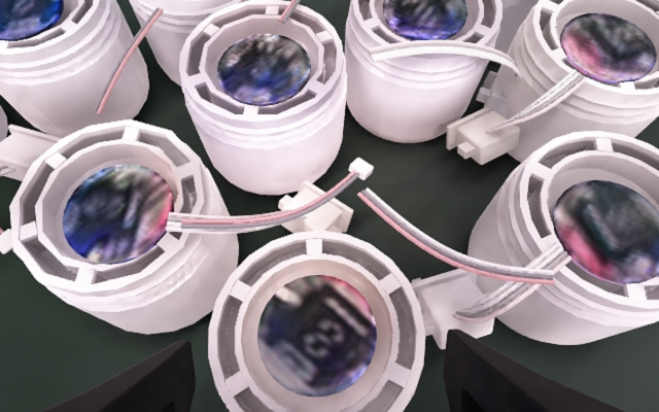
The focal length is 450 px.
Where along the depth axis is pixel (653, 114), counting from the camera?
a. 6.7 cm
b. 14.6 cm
b
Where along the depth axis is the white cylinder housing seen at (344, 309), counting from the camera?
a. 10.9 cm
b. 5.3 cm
a
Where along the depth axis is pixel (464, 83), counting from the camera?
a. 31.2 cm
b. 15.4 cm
b
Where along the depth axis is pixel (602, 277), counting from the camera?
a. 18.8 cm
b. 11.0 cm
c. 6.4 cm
b
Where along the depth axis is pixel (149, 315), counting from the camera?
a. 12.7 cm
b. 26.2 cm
a
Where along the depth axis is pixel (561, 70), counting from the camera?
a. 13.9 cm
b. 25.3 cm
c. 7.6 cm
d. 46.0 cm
a
